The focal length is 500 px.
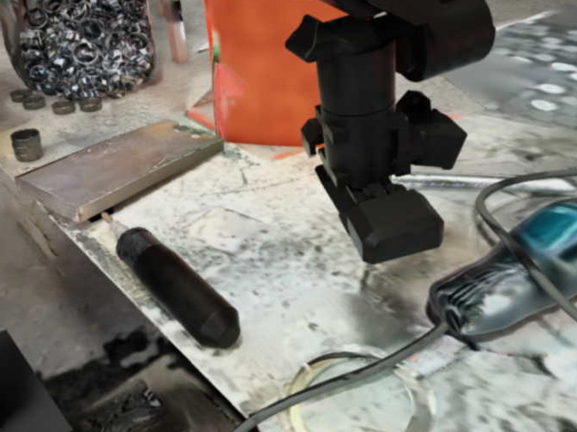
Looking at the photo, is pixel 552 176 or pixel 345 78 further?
pixel 552 176

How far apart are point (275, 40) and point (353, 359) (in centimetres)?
44.5

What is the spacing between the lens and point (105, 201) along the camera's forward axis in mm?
600

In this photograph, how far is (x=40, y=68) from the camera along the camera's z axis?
0.93 meters

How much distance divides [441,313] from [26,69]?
33.51 inches

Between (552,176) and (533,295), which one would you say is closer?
(533,295)

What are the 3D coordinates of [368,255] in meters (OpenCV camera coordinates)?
(0.056, 0.028, 0.356)

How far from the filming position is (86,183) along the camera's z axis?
2.024 feet

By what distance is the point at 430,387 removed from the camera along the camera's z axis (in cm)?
42.2

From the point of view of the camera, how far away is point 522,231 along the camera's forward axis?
528 mm

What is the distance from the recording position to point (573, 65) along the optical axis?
1.11 metres

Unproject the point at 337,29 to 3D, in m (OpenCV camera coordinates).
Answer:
(0.033, -0.125, 0.333)

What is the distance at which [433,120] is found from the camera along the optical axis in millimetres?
414

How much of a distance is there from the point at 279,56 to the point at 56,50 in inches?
20.11

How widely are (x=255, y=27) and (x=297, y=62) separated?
74 mm

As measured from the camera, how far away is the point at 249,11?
665mm

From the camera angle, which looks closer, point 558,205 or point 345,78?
point 345,78
